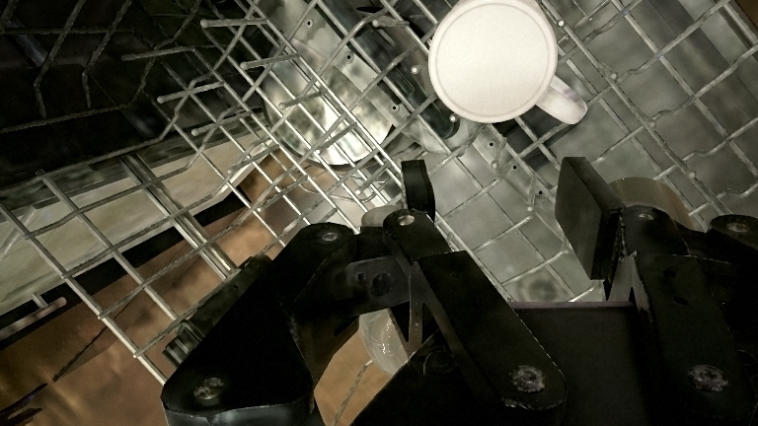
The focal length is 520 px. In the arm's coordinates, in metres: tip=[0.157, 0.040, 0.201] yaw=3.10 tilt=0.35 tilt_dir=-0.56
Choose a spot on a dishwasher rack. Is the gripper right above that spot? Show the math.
Dishwasher rack: at (329, 39)
Where the gripper would land: (527, 102)
Error right in the image ≈ -0.191 m
Error up in the image ≈ 0.039 m
Image right, in the arm's axes = (cos(yaw), sin(yaw)) = (cos(3.10), sin(3.10)) = (-0.999, 0.042)
Image up, in the arm's axes = (-sin(yaw), cos(yaw)) = (-0.042, -0.999)
Move = error right × image right + error up × image up = -0.191 × (-0.999, 0.042) + 0.039 × (-0.042, -0.999) = (0.189, -0.047) m
Goal = tip + move = (0.157, 0.040) + (0.189, -0.047) = (0.346, -0.007) m
Length of the move = √(0.189² + (-0.047)²) = 0.195 m
Lined up (within 0.02 m)? 0.195 ≥ 0.02, so no
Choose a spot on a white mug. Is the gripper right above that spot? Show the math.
White mug: at (493, 80)
Where the gripper would land: (527, 102)
Error right in the image ≈ -0.023 m
Error up in the image ≈ 0.014 m
Image right, in the arm's axes = (cos(yaw), sin(yaw)) = (cos(3.10), sin(3.10)) = (-0.999, 0.042)
Image up, in the arm's axes = (-sin(yaw), cos(yaw)) = (-0.042, -0.999)
Move = error right × image right + error up × image up = -0.023 × (-0.999, 0.042) + 0.014 × (-0.042, -0.999) = (0.022, -0.015) m
Goal = tip + move = (0.157, 0.040) + (0.022, -0.015) = (0.179, 0.025) m
Length of the move = √(0.022² + (-0.015)²) = 0.027 m
Lined up (within 0.02 m)? 0.027 ≥ 0.02, so no
